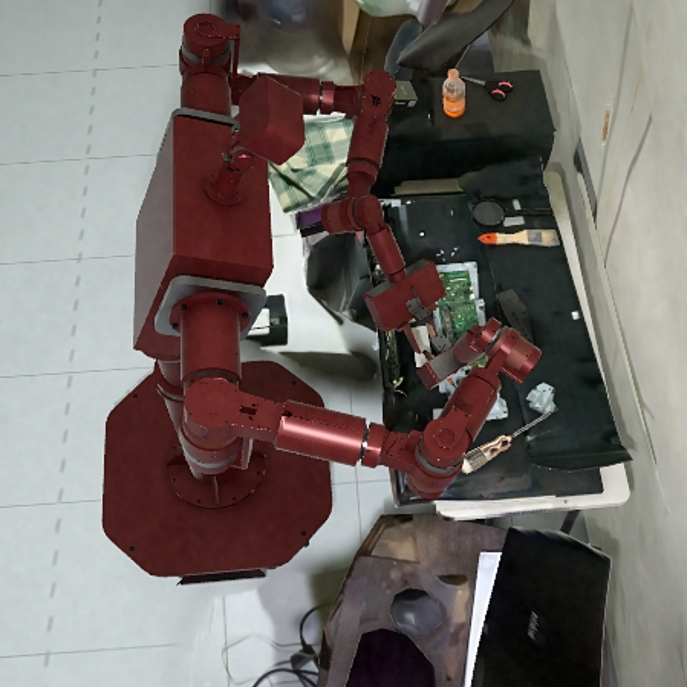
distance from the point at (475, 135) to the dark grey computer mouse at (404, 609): 3.4 ft
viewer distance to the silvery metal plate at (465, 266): 7.3 ft
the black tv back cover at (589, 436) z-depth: 6.6 ft
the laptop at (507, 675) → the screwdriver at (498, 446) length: 1.4 ft
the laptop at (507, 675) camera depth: 5.9 ft
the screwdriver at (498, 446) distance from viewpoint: 6.5 ft
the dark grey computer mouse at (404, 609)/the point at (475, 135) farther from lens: the point at (475, 135)
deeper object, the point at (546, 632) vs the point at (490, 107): the point at (490, 107)
